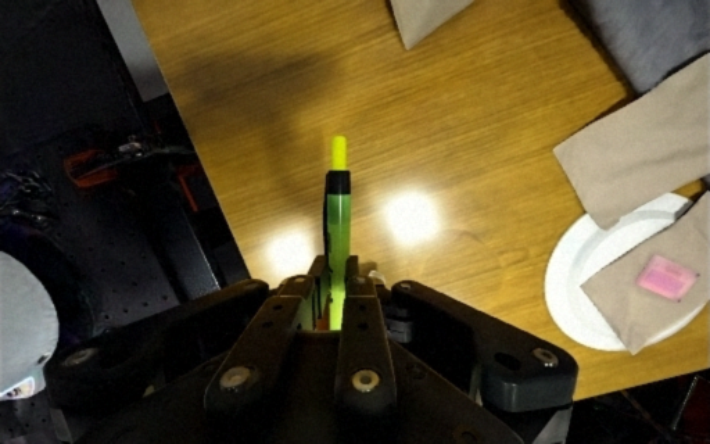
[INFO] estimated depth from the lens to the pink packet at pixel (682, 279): 257 mm
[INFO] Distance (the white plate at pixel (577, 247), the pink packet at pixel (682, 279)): 109 mm
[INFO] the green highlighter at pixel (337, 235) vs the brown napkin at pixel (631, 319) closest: the green highlighter
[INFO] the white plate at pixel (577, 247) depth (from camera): 265 mm
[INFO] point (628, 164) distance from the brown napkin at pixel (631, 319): 170 mm
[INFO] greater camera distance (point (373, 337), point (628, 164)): point (628, 164)
